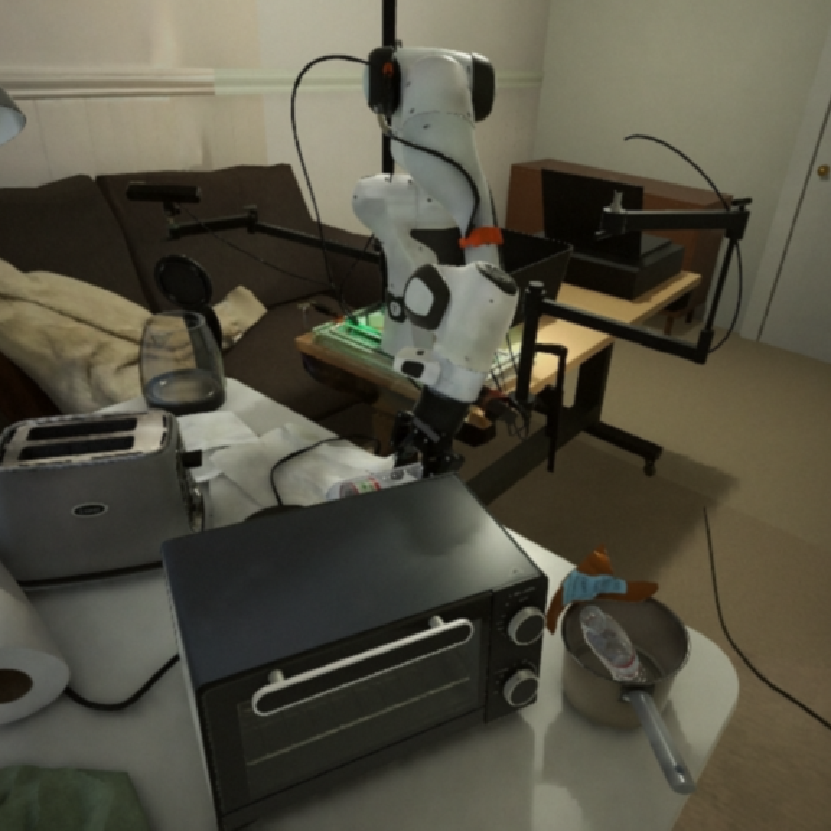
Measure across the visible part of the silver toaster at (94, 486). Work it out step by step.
True span: about 23.2 cm
Endpoints: (86, 414), (105, 579)
Span in pixels = sqrt((105 - 86)^2 + (579 - 414)^2) = 166 px
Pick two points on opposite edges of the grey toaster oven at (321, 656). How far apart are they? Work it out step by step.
True span: about 35.9 cm
Endpoints: (186, 689), (546, 602)
Span in pixels = sqrt((546 - 186)^2 + (689 - 602)^2) = 370 px
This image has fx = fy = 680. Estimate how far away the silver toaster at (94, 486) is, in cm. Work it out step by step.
Distance = focal length * true span / span in pixels = 680 * 23.2 / 166 = 95.0 cm
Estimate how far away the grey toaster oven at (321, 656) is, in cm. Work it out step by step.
Distance = focal length * true span / span in pixels = 680 * 35.9 / 370 = 66.0 cm
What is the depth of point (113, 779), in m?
0.69
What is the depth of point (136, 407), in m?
1.34
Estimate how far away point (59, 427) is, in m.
0.94
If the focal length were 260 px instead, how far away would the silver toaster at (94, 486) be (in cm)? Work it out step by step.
Distance = focal length * true span / span in pixels = 260 * 23.2 / 166 = 36.3 cm
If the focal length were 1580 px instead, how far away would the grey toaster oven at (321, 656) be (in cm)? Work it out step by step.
Distance = focal length * true span / span in pixels = 1580 * 35.9 / 370 = 153.3 cm
